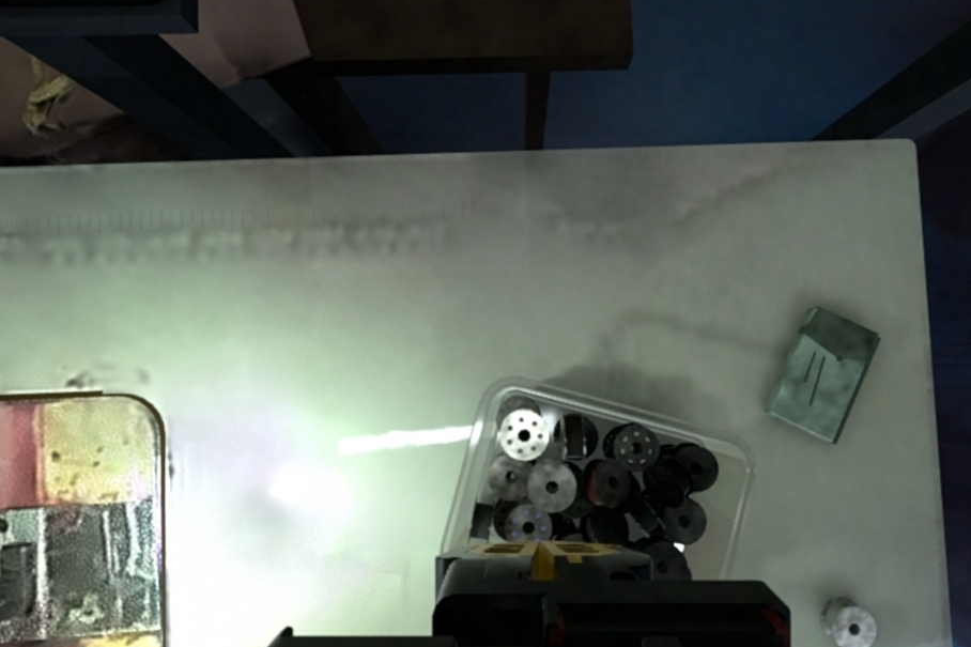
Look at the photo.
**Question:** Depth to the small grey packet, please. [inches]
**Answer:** 8.4 inches

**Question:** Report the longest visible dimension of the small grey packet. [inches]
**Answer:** 2.3 inches

